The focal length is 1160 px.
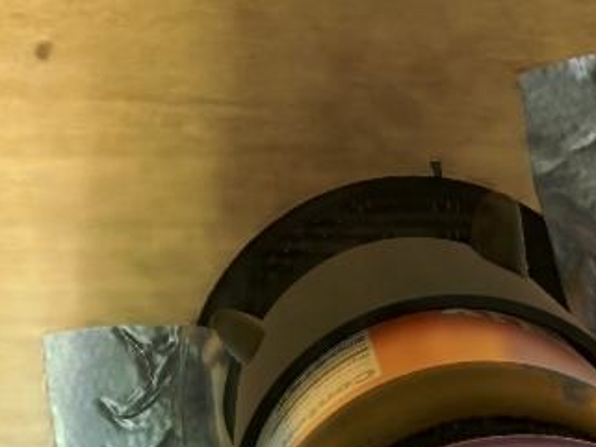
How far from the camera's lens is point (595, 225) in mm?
265

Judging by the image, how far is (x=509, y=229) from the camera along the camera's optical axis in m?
0.250

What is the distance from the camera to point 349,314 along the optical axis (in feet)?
0.667

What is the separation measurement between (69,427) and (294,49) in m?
0.102

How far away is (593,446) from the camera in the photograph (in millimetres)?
140

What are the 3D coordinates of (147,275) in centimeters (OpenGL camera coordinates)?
(-3.5, -1.2, -26.6)

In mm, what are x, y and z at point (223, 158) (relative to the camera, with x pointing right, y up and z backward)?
(-17, 15, -263)

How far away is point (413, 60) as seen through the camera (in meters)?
0.260

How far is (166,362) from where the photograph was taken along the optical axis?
26.9 centimetres

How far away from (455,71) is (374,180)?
3.1 centimetres

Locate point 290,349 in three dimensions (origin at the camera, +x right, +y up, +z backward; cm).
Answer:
(-0.1, -2.3, -20.9)

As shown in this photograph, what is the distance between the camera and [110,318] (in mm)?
268

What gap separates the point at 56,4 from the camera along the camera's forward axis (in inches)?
10.15

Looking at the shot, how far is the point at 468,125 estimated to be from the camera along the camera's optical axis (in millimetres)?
263

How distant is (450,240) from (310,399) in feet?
0.274
